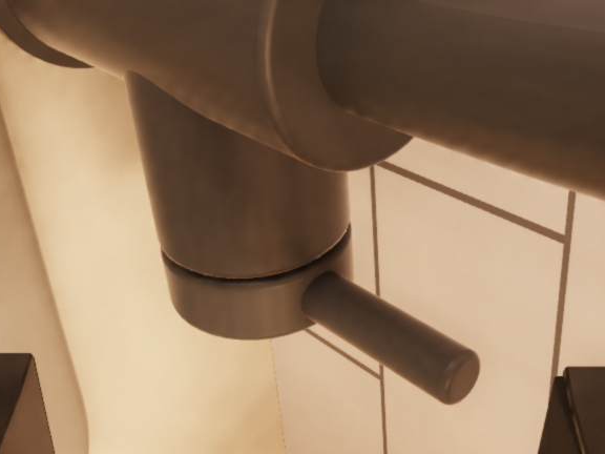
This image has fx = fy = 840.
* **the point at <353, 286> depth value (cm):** 12
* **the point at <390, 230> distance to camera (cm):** 15
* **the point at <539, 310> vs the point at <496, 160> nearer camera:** point at <496, 160>
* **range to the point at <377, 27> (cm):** 8
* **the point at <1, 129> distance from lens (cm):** 13
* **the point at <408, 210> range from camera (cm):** 14
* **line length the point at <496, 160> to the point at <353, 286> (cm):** 5
